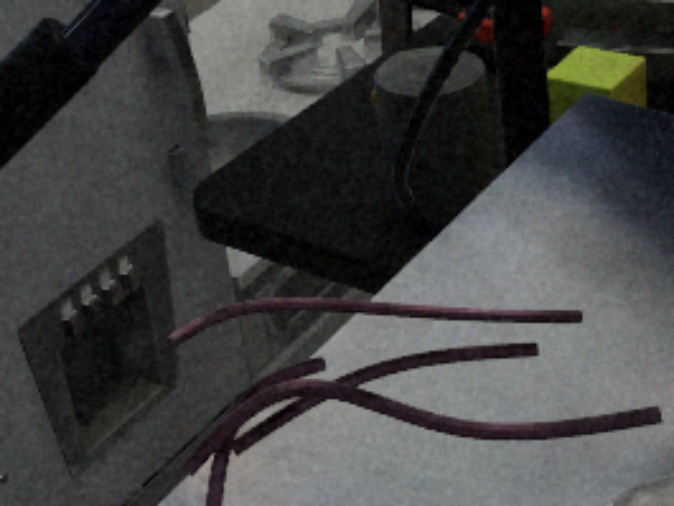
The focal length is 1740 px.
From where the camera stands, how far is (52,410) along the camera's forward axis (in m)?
1.063

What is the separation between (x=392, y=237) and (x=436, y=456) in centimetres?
35.6

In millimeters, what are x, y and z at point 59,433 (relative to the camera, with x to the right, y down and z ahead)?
(-172, 112, 1074)

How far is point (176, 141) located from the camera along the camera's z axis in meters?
1.113

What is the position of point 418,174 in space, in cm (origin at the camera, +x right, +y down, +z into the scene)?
(3.2, -3.1, 68.7)

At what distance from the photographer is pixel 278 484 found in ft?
1.130

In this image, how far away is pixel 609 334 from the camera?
38.1 centimetres

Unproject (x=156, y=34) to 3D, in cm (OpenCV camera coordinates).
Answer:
(-11.0, -13.3, 105.8)

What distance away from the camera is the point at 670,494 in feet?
0.941

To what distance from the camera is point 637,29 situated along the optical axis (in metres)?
0.750

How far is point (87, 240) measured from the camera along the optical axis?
3.481 ft

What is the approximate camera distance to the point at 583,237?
41.2 centimetres

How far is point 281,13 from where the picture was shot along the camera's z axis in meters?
1.501
